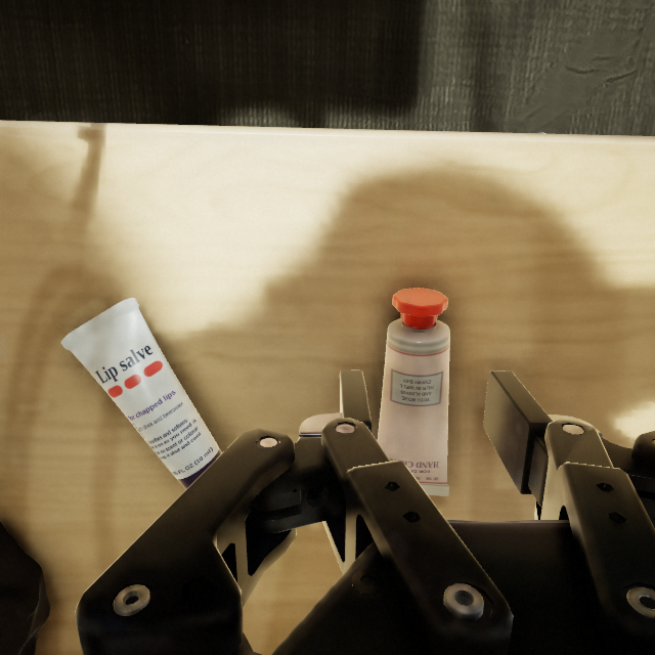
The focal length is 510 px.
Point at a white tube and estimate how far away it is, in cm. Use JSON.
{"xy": [122, 337], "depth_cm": 17.2}
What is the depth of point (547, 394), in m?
0.186
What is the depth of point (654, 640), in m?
0.065
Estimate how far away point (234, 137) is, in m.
0.158
